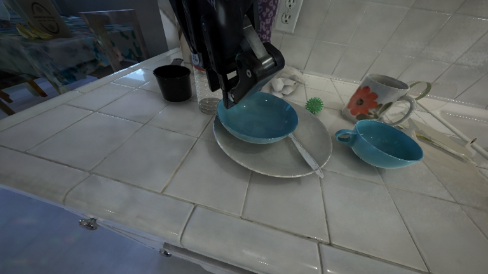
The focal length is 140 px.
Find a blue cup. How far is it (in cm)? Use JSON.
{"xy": [363, 139], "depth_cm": 24.0}
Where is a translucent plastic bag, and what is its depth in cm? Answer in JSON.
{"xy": [459, 147], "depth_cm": 33.8}
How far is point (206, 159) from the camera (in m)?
0.239
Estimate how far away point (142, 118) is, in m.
0.292
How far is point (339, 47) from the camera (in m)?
0.508
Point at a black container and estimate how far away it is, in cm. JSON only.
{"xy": [168, 83], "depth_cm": 30.4}
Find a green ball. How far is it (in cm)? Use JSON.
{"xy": [314, 102], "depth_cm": 35.2}
